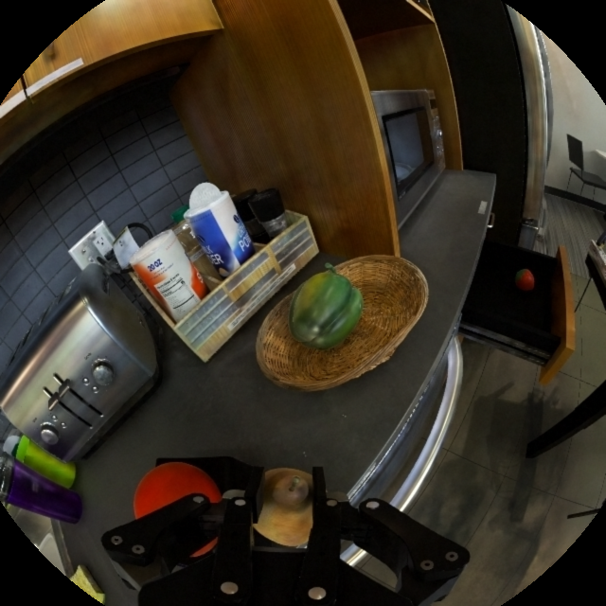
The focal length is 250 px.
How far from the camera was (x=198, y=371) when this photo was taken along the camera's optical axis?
36.2 centimetres

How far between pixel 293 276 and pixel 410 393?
29.0 centimetres

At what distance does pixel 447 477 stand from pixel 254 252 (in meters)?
1.061

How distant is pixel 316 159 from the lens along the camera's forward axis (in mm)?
333

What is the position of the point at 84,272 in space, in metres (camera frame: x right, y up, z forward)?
(-0.369, 0.052, 0.306)

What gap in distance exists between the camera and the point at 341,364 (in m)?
0.288

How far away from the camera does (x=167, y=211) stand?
1.727 ft

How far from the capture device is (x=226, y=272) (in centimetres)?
38.0

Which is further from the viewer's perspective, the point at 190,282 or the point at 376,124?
the point at 190,282

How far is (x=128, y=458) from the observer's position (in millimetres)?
267

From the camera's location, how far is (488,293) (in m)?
0.427

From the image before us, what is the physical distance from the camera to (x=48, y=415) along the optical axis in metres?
0.210

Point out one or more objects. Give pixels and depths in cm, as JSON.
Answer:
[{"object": "silver toaster", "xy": [82, 371], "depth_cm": 25.0}, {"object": "brown wicker basket", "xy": [379, 312], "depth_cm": 32.7}, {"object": "green bell pepper", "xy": [328, 325], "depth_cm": 25.9}, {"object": "canister", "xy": [161, 252], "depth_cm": 27.9}]

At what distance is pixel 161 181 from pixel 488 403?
56.65 inches

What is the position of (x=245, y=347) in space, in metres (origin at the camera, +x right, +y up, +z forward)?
(-0.087, -0.068, 0.368)

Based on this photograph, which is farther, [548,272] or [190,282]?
[548,272]

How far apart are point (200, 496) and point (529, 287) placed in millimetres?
609

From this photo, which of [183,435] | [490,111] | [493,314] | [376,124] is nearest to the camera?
[376,124]
